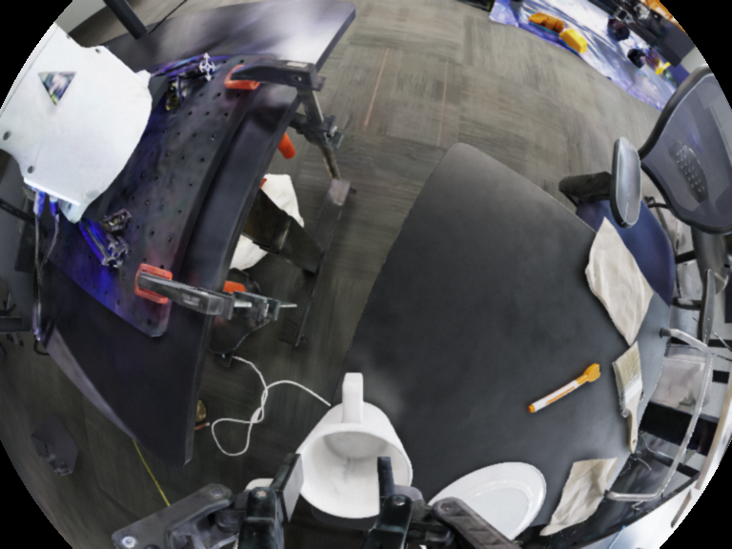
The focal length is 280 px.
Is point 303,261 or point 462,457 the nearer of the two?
point 462,457

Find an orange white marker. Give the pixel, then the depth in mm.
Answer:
[538,404], 252 mm

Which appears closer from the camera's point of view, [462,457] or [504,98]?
[462,457]

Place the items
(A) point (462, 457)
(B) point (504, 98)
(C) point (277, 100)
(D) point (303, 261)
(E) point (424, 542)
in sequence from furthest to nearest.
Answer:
(B) point (504, 98) → (D) point (303, 261) → (A) point (462, 457) → (C) point (277, 100) → (E) point (424, 542)

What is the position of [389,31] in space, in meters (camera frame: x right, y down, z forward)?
(0.129, -1.341, 1.112)

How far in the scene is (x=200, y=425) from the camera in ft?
2.997

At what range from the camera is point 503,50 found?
110.2 centimetres

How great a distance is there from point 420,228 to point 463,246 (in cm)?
5.0

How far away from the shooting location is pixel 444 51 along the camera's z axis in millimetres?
1094

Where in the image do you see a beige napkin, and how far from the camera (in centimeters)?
[588,479], 23.8 centimeters

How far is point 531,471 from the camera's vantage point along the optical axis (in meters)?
0.247

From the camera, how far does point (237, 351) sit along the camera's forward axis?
0.958 m

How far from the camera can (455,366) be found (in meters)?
0.268

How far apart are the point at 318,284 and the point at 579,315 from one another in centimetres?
83.1

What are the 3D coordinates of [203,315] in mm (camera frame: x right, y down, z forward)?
(-137, 34, 204)

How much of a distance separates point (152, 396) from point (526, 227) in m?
0.442

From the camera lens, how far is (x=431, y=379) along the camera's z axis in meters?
0.267

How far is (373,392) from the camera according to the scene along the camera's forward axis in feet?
0.874

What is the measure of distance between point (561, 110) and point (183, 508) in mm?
1814

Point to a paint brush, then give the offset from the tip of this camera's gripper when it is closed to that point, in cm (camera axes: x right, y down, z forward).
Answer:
[632,391], offset (40.5, 6.3, 11.5)
